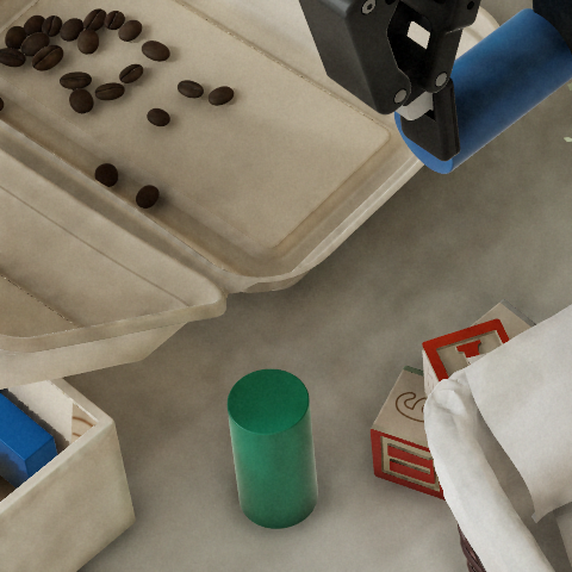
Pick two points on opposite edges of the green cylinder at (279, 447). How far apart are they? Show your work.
Real span ≈ 2.8 cm
Opposite edges: (233, 453), (313, 444)
Span in pixels = √((313 - 233)² + (453 - 444)²) = 81 px
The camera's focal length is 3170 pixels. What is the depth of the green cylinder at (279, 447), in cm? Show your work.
Distance = focal length · real span / span in pixels = 3170 · 2.8 / 81 = 109.6 cm
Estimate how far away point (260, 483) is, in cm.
111.7
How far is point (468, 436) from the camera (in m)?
1.054
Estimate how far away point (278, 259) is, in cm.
121.1
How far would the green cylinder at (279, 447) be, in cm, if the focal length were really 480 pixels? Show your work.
Distance = focal length · real span / span in pixels = 480 · 2.8 / 81 = 16.6 cm
